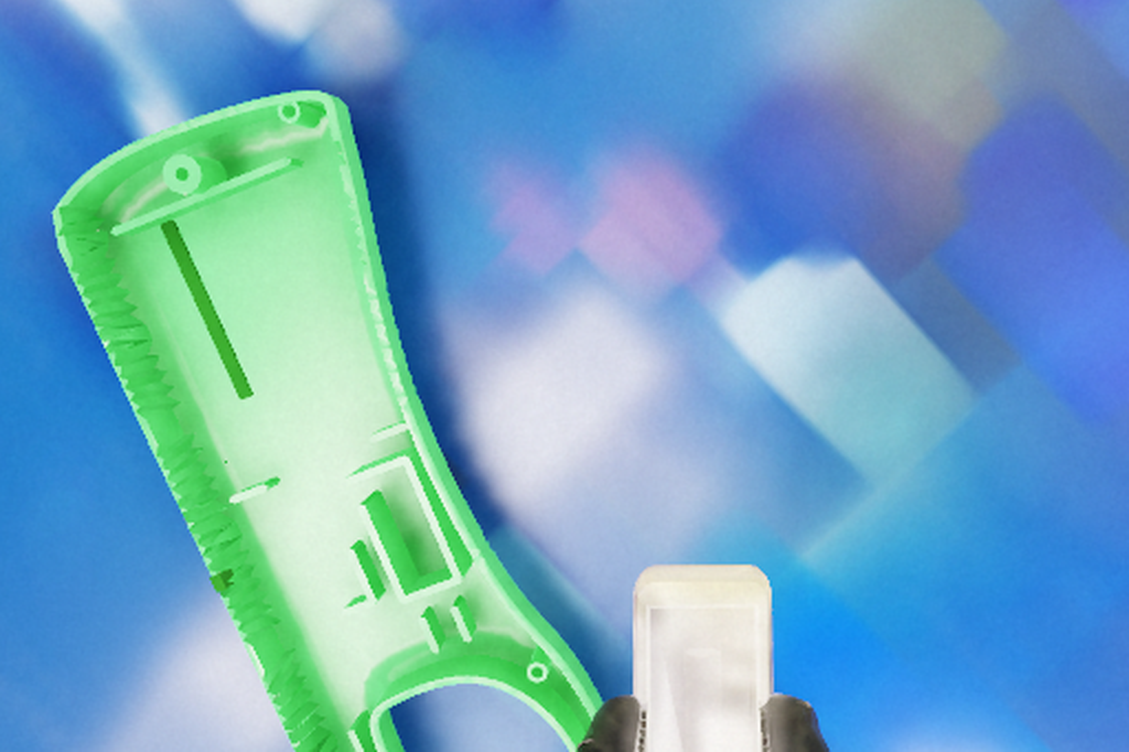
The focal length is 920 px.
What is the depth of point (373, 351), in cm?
13.1
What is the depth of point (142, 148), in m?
0.120
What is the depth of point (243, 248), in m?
0.129
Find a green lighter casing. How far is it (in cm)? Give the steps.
Position in the image: (263, 457)
Endpoints: (179, 123), (423, 692)
Span in pixels = sqrt((423 - 179)^2 + (692 - 123)^2) = 619 px
Actual span ≈ 8.6 cm
Distance = focal length * actual span / span in pixels = 920 * 8.6 / 619 = 12.8 cm
